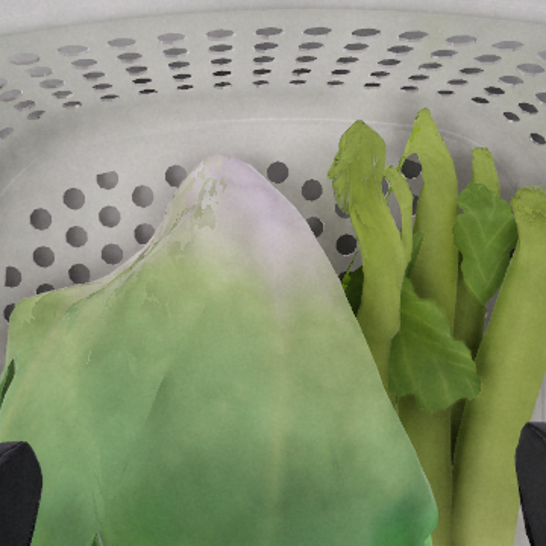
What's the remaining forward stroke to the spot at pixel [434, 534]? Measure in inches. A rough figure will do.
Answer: About 2 inches.
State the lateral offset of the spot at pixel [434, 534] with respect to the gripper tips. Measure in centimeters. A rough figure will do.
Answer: It comes to 5 centimeters to the right.
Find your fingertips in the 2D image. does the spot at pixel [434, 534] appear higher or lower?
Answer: The spot at pixel [434, 534] is lower in the 2D image.
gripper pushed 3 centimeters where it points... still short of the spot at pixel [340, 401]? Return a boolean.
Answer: true
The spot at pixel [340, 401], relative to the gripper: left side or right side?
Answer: I'm going with right.
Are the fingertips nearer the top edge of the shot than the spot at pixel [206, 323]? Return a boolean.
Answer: False.
